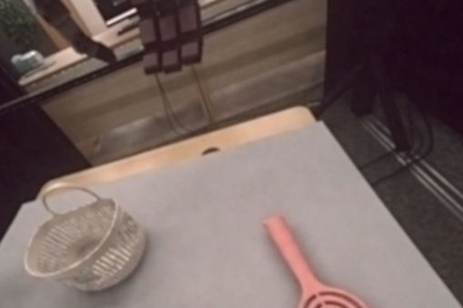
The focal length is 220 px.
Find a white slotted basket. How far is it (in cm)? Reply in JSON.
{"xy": [88, 242], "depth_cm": 44.1}
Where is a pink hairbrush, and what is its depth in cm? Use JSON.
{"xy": [296, 259], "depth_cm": 28.1}
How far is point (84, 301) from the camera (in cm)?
37.2
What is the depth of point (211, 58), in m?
1.435
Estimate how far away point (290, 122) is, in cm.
52.4
